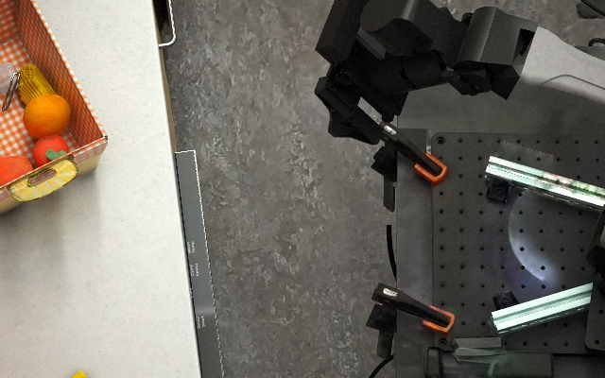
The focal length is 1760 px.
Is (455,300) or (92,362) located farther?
(455,300)

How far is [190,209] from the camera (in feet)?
7.284

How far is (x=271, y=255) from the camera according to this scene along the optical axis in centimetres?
306.5

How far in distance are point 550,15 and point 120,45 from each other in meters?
1.226

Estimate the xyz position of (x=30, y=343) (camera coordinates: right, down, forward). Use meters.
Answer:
(-0.322, 0.183, 2.083)

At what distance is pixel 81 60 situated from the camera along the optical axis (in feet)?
7.342

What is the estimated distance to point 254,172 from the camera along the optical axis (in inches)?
123.28

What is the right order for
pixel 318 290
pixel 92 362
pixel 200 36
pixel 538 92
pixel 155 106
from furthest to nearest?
1. pixel 200 36
2. pixel 318 290
3. pixel 155 106
4. pixel 92 362
5. pixel 538 92

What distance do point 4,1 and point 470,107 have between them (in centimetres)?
62.6

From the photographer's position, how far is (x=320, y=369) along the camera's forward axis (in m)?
2.978

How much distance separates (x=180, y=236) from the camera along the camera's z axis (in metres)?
2.135

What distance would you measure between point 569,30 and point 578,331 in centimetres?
114.9

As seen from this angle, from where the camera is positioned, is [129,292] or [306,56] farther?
[306,56]

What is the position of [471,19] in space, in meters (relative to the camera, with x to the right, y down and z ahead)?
(0.172, -0.173, 1.799)

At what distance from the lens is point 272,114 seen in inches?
125.11

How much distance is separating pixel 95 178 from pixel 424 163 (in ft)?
1.406

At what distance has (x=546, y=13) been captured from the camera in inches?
128.00

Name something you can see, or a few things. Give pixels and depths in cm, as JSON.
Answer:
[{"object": "orange toy", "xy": [50, 116], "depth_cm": 212.3}]
